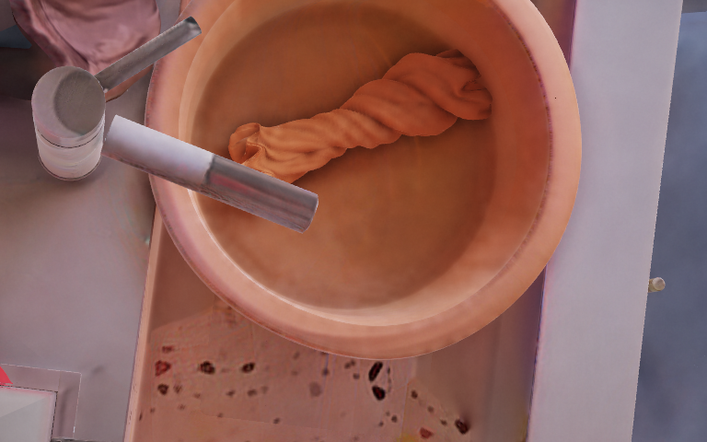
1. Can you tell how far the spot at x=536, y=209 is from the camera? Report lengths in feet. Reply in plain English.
5 feet, roughly.
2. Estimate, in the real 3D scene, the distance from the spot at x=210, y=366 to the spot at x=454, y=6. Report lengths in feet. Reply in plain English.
That's roughly 1 foot.
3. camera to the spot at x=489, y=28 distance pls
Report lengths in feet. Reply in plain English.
Estimated at 5 feet.
